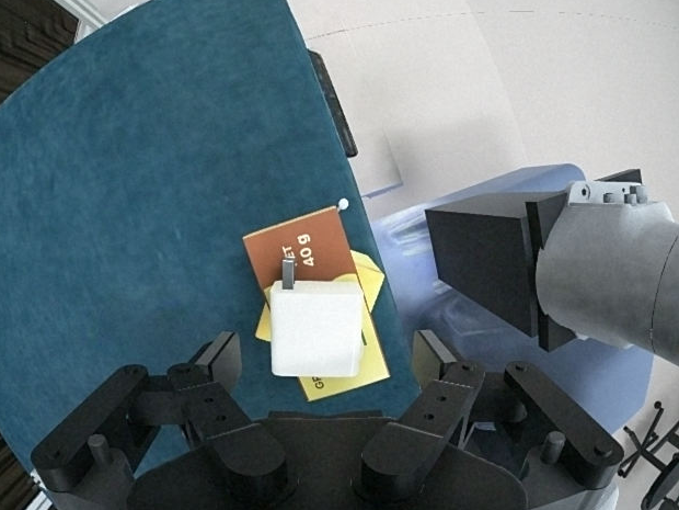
[request] the depth at the spot at pixel (426, 143)?
[A] 0.93m [B] 0.32m [C] 0.55m
[reply] [A] 0.93m
[request] So how far away from us is the white adapter near (303, 315) in this picture?
[A] 0.34m [B] 0.12m [C] 0.17m [D] 0.24m
[reply] [C] 0.17m
[request] From where this photo was taken, how far away is the spot at pixel (134, 432)?
[A] 0.15m [B] 0.49m [C] 0.27m [D] 0.08m
[reply] [D] 0.08m
